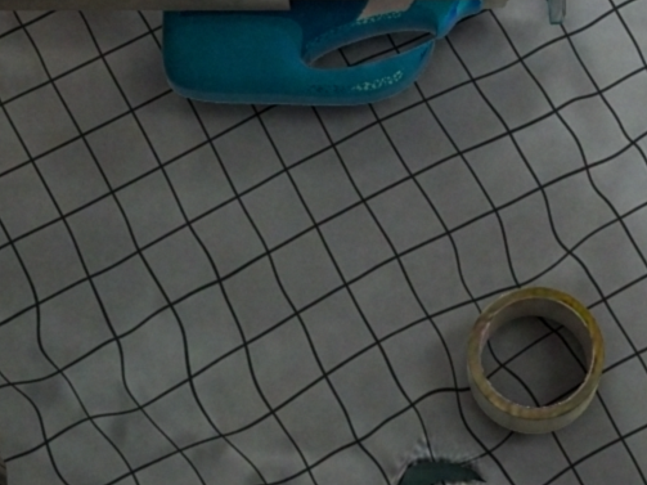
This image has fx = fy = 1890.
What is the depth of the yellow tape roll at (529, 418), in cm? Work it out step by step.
Actual span: about 9.8 cm
Edges: (535, 287), (535, 433)
Span in the image = 433 - 287 = 146 px
Distance = focal length * actual span / span in the image = 1890 * 9.8 / 146 = 126.9 cm
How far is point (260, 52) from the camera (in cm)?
129.2
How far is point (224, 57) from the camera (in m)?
1.29
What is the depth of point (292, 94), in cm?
130.6
